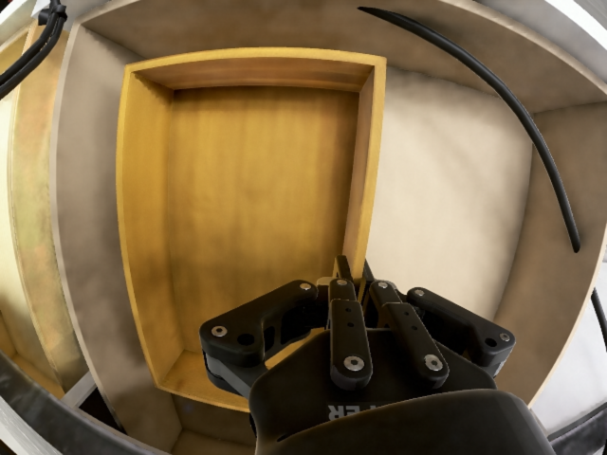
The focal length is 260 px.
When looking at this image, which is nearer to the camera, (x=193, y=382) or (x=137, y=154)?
(x=137, y=154)

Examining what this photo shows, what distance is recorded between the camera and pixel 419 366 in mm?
66

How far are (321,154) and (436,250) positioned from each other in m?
0.130

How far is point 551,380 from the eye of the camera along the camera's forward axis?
0.581ft

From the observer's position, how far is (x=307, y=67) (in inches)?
4.99

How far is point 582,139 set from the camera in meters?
0.114

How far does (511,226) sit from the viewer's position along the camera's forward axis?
200 millimetres

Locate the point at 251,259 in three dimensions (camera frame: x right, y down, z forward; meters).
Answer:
(-0.040, 0.025, 0.201)

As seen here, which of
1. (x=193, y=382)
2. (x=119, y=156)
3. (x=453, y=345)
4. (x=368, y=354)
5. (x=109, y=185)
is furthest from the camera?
(x=193, y=382)

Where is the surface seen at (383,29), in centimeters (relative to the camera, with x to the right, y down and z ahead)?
(4.9, -12.0, 12.4)

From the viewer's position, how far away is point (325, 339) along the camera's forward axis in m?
0.086

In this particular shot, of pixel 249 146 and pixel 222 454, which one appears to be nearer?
pixel 249 146

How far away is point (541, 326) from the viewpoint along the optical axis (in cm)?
15.0

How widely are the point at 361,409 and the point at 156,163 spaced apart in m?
0.193

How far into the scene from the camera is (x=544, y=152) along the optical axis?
116mm

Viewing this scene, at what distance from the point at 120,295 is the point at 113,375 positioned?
0.257ft

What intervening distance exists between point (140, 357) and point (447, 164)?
13.74 inches
